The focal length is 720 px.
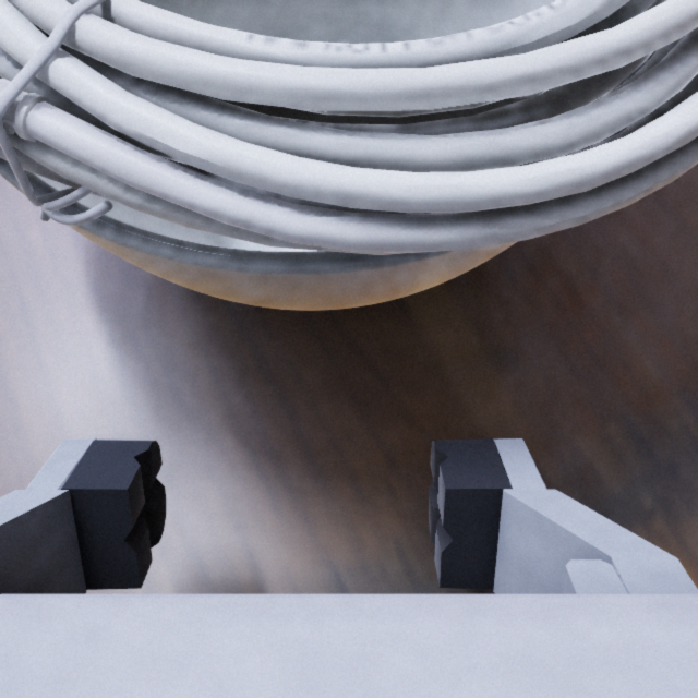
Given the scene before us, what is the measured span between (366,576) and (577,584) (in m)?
0.07

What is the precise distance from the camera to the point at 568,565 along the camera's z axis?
3.29 inches

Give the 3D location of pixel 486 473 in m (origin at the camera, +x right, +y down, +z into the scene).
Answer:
(0.020, 0.018, 0.105)

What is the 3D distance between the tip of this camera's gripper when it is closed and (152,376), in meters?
0.06

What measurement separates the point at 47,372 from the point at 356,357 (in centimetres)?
7.3

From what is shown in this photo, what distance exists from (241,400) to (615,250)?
102 millimetres

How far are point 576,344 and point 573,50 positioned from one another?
0.10m

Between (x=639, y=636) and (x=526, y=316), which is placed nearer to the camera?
(x=639, y=636)

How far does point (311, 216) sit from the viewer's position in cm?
8.7

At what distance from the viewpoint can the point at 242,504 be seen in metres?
0.16

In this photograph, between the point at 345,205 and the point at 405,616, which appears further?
the point at 345,205

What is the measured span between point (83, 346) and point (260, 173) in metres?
0.11

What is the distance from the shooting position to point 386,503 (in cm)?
15.6

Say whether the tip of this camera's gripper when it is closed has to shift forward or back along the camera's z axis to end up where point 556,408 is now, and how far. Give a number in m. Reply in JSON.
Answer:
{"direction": "forward", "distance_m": 0.043}

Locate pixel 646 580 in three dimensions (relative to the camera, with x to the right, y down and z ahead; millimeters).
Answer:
(34, 26, 81)

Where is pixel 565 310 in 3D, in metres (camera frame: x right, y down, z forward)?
(0.053, -0.009, 0.176)

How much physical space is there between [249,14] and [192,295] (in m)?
0.08

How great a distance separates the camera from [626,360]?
6.69 inches

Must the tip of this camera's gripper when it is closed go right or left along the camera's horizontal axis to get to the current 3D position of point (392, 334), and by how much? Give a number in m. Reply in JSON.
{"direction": "right", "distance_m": 0.019}

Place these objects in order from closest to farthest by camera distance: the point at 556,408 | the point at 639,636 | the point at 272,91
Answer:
the point at 639,636 → the point at 272,91 → the point at 556,408

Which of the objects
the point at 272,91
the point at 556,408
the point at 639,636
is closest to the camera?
the point at 639,636

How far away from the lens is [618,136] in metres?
0.10

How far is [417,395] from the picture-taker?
0.17 meters

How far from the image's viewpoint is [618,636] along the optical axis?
0.205ft

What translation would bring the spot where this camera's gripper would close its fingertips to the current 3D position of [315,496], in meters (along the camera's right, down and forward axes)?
(0.002, 0.011, 0.035)

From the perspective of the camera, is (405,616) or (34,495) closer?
(405,616)

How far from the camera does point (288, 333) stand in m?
0.17
